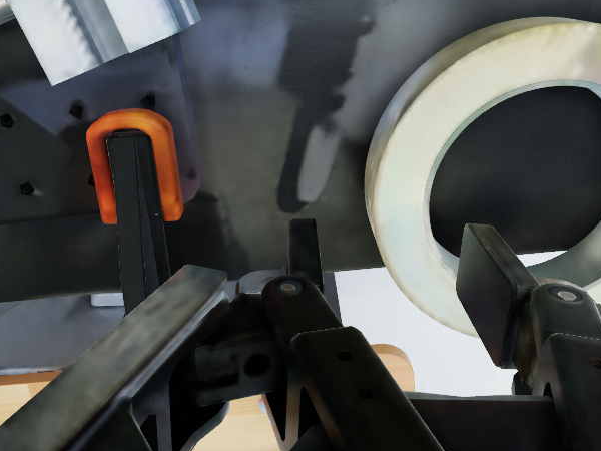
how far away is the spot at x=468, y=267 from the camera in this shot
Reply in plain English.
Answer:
163 millimetres or so.
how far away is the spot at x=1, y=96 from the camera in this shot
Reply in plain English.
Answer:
Maybe 200 millimetres.
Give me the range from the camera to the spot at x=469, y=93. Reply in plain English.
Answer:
It's roughly 190 millimetres from the lens.
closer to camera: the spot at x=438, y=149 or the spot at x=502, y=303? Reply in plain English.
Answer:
Looks like the spot at x=502, y=303.
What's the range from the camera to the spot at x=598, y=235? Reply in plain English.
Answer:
232 millimetres.
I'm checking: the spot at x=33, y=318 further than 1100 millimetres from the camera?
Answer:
No
